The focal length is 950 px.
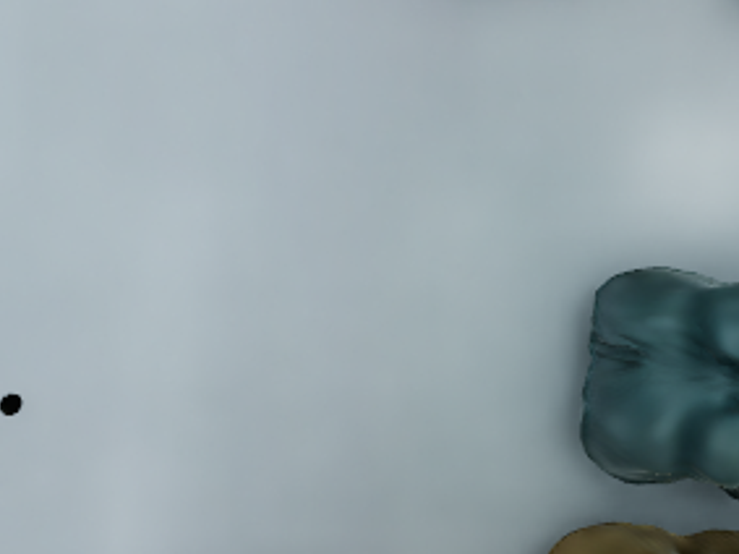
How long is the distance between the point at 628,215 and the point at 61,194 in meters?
0.091

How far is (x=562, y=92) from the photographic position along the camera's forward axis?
0.158 metres

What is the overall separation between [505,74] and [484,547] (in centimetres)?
7.6

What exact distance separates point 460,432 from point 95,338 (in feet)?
0.198

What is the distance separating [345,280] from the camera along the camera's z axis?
153 mm

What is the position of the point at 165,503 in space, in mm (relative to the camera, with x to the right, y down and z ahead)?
(-32, 36, 148)

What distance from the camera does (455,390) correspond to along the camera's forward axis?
0.504ft

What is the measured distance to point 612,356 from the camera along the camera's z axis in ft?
0.486

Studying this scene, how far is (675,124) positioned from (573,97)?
0.017 meters

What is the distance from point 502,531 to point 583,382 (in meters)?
0.027

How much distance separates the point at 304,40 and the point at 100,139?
0.036 m

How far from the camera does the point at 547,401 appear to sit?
15.5 centimetres

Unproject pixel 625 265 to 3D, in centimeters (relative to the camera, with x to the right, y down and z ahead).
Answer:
(4.0, -0.2, 15.8)

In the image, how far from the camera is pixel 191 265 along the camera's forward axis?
0.150 metres

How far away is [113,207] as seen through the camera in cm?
14.9

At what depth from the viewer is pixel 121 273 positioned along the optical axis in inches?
5.85

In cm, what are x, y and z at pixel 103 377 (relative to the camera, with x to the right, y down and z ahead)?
(-4.2, 1.6, 14.7)

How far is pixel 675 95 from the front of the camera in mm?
160
